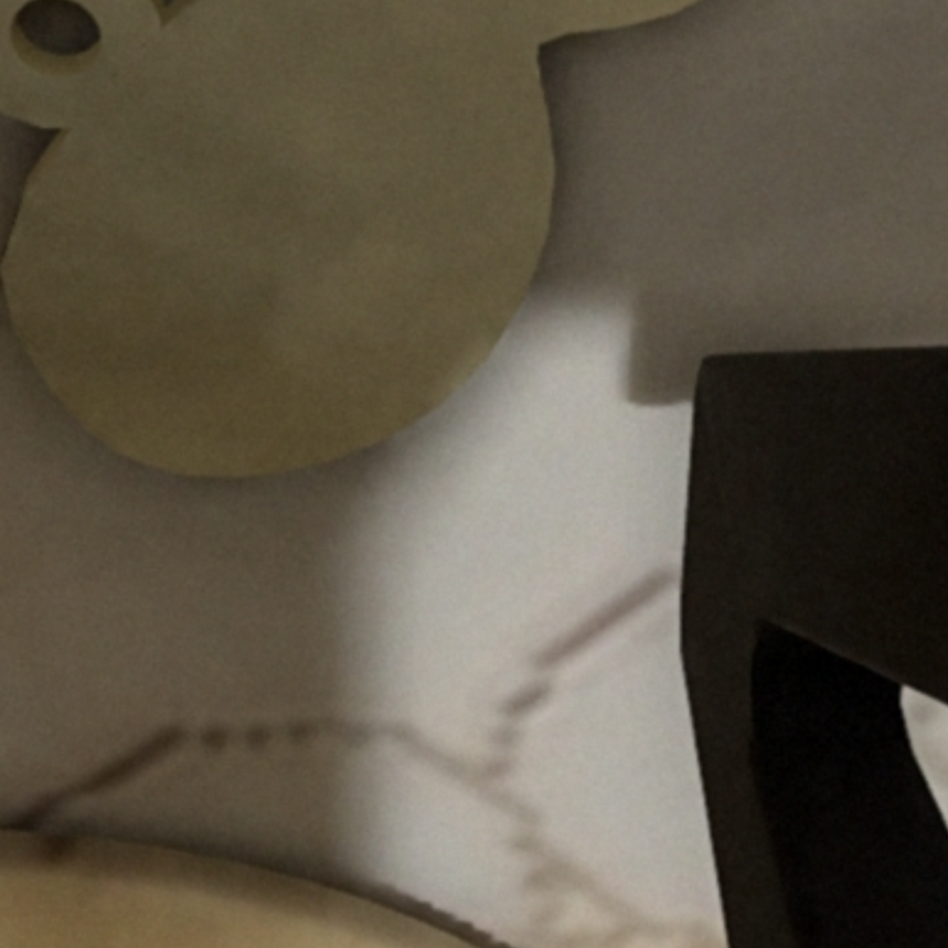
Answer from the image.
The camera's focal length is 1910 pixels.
Prompt: Where does the pale yellow fish-shaped tag at (279, 264) lie vertically with respect to the gripper's line of approach, according to the wrist camera? Answer in inches.
Response: up 0.3 inches

Prompt: Tell me the along-axis distance from the gripper's tips to the pale yellow fish-shaped tag at (279, 264). Answer in inches.
Response: 0.3 inches

Prompt: From the fingertips, how far forward (along the gripper axis) is the spot at (80, 124)? Answer in inches.
Response: 0.2 inches

